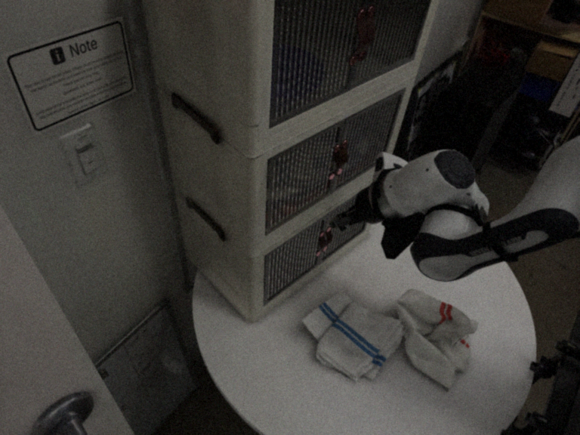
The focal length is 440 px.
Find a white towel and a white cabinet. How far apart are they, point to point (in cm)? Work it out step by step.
White towel: pixel (377, 335), depth ~ 105.5 cm
White cabinet: pixel (299, 259), depth ~ 109.1 cm
Offset across the image ~ 26.1 cm
Depth offset = 109.1 - 105.5 = 3.6 cm
Total distance = sqrt(offset across the image**2 + depth offset**2) = sqrt(26.1**2 + 3.6**2) = 26.3 cm
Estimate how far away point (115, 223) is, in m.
0.99
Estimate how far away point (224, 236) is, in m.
0.94
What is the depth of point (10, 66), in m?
0.65
